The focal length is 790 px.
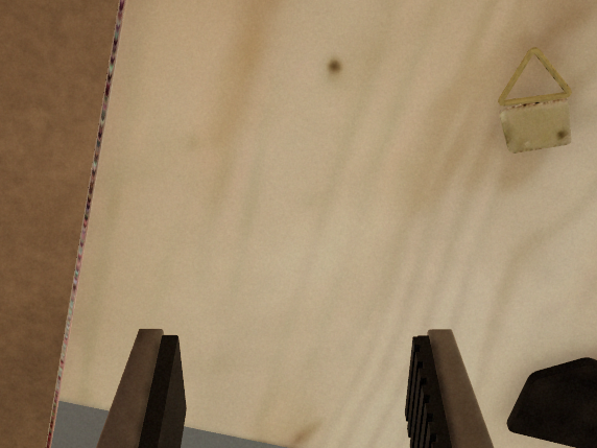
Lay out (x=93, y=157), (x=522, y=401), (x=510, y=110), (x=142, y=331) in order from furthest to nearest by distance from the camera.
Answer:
(x=522, y=401)
(x=510, y=110)
(x=93, y=157)
(x=142, y=331)

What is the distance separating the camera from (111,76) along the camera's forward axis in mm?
155

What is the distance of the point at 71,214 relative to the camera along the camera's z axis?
0.17 metres

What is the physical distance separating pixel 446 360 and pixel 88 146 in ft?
0.27

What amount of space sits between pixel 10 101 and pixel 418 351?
9.3 centimetres

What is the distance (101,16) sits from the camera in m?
0.15

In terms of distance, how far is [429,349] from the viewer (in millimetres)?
144

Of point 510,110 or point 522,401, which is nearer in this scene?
point 510,110

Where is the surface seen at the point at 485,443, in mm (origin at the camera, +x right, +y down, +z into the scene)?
(30, 35, 125)

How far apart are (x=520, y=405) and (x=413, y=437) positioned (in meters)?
0.12

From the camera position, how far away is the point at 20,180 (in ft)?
0.55

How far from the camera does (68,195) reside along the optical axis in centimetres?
16.9

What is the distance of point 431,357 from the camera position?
5.60 inches

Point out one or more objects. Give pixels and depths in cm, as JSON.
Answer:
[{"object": "small black block", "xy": [552, 404], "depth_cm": 25.1}, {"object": "brass picture hanger", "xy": [531, 132], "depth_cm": 20.0}]

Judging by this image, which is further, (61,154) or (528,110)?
(528,110)

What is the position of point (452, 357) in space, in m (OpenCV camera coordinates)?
(0.027, 0.024, 0.141)

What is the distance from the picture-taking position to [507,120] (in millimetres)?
198

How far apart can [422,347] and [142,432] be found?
0.170ft
